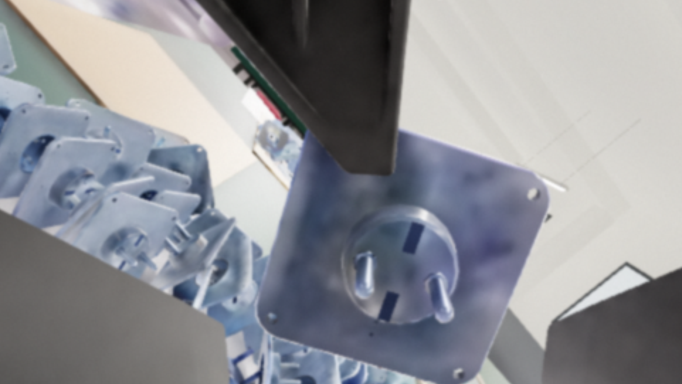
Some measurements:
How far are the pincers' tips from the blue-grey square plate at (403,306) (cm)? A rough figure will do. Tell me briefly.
Something like 4 centimetres.
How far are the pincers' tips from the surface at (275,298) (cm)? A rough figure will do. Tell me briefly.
Something like 6 centimetres.
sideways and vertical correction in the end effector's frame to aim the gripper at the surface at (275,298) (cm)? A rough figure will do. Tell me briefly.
Shift 3 centimetres left and 2 centimetres down.
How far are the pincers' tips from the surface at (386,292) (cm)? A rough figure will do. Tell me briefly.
Something like 4 centimetres.
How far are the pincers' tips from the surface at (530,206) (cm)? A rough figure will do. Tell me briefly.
Something like 6 centimetres.
